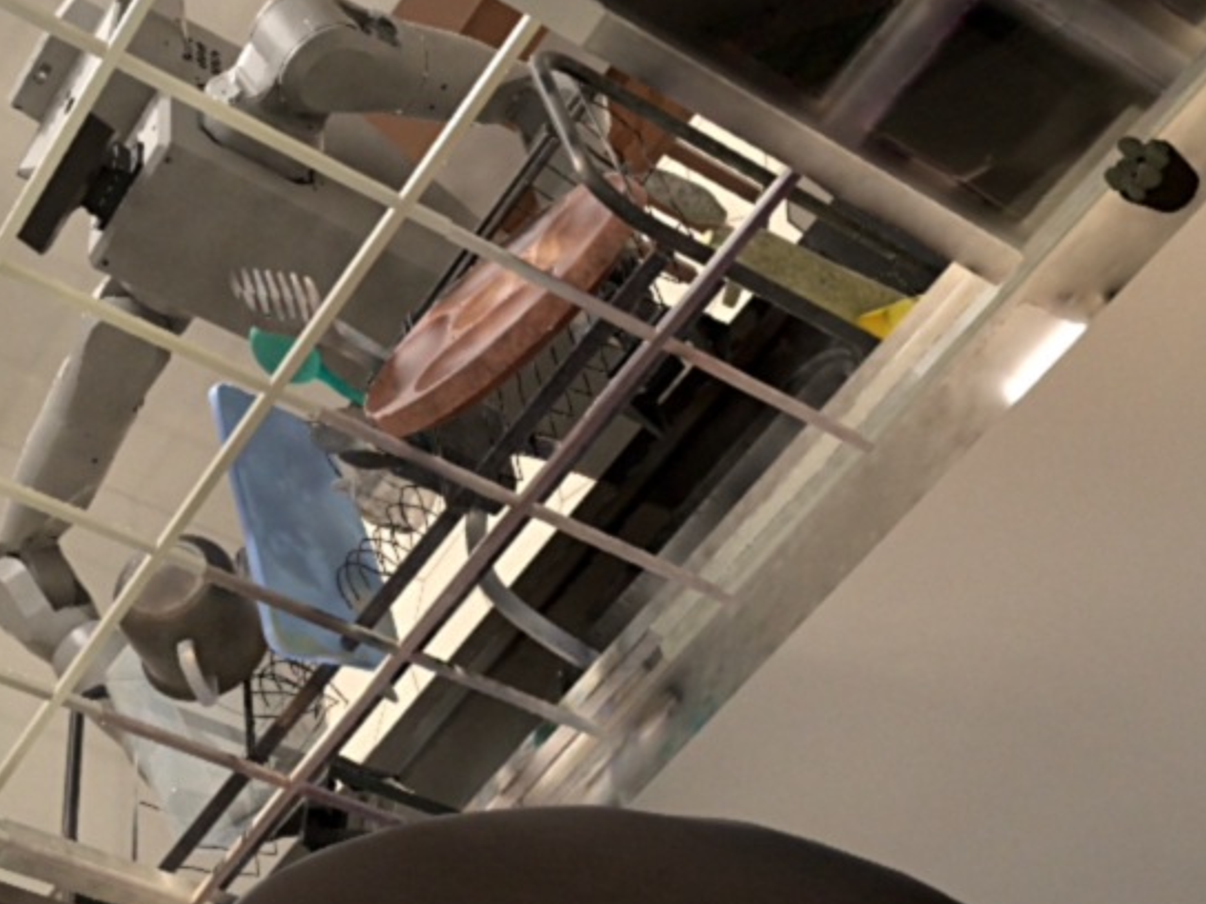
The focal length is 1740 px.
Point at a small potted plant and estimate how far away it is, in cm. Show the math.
Position in the image: (1153, 176)
Edge pixels: (1120, 159), (1196, 192)
Apparent size = √((1196 - 1120)² + (192 - 159)²) = 83 px
Actual size ≈ 4.9 cm
Distance = focal length · actual size / apparent size = 1740 · 4.9 / 83 = 102.7 cm
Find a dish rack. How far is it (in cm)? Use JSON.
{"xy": [637, 286], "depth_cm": 131.0}
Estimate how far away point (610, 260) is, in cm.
132.0
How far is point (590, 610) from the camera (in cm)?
205.2
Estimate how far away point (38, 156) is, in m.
2.096
